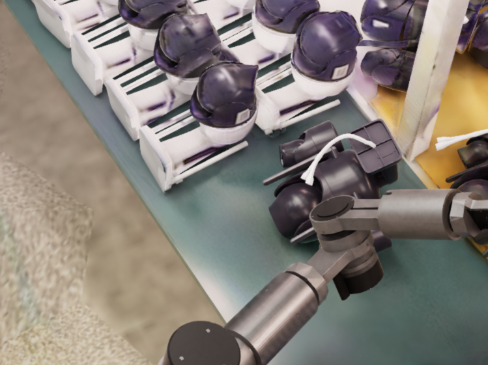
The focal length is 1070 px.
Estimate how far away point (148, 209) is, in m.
1.60
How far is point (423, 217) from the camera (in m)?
1.23
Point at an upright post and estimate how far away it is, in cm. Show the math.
Position in the image: (439, 30)
Edges: (415, 56), (450, 66)
Size in pixels = sqrt((450 - 415)^2 + (66 - 56)^2) = 36 px
Physical size ≈ 5.0 cm
Distance = focal length * physical size / size in pixels = 1070 * 5.0 / 36 = 148.6 cm
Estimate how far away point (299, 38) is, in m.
1.62
